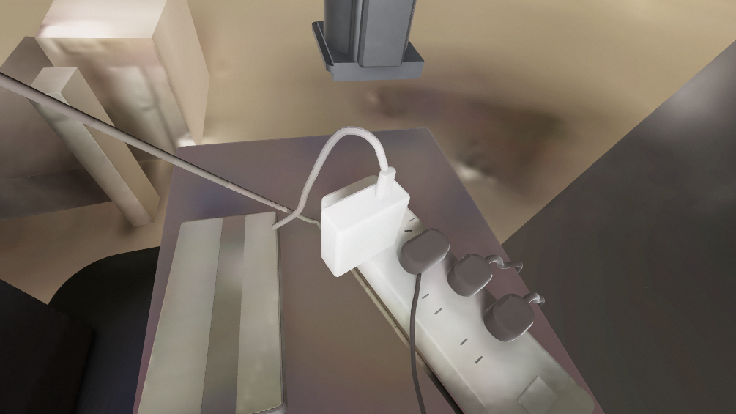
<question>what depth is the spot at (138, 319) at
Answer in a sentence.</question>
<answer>The camera is 22.3 inches from the spot at (138, 319).</answer>
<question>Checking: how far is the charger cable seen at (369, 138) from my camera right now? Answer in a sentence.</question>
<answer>That's 6.1 inches.</answer>
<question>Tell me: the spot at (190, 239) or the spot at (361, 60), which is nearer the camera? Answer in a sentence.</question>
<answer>It's the spot at (361, 60).</answer>
